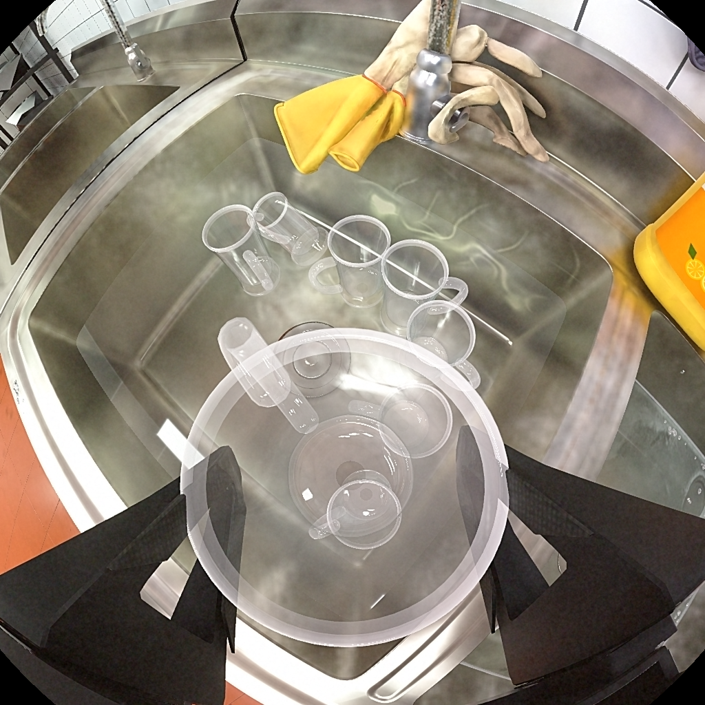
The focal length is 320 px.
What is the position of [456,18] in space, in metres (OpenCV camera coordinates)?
(0.079, -0.256, 0.136)

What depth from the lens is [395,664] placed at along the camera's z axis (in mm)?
146

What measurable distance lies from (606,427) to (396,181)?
325 mm

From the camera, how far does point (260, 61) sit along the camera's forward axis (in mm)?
331

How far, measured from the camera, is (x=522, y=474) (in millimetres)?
57

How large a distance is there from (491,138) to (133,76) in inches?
32.54

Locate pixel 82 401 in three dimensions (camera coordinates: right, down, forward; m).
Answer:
(-0.287, 0.052, 0.249)

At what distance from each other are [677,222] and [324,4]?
428 millimetres

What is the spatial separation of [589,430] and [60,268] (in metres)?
0.558

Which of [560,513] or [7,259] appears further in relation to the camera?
[7,259]

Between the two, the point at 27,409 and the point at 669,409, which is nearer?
the point at 27,409

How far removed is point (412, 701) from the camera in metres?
0.132

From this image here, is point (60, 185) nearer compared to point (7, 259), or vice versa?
point (7, 259)

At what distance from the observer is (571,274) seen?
0.867 ft

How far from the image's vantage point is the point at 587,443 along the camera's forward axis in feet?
0.593

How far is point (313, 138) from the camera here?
279 mm

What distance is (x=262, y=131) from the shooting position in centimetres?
37.8
